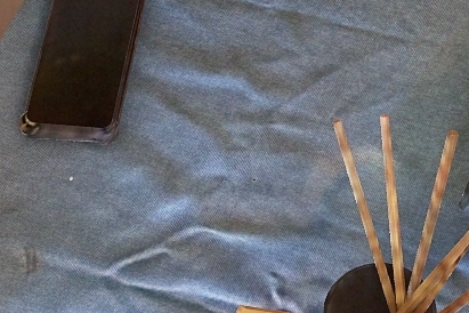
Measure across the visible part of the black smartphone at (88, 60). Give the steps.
True size: about 8.0 cm
Opposite edges: (40, 50), (131, 70)
Size in pixels = sqrt((131 - 40)^2 + (70 - 50)^2) = 93 px
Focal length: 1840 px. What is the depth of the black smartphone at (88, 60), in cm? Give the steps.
Distance from the camera = focal length * true size / size in pixels = 1840 * 8.0 / 93 = 158.3 cm
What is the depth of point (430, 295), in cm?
129.5
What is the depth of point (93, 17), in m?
1.565
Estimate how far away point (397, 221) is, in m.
1.293
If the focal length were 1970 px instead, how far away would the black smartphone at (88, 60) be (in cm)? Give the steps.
Distance from the camera = focal length * true size / size in pixels = 1970 * 8.0 / 93 = 169.5 cm
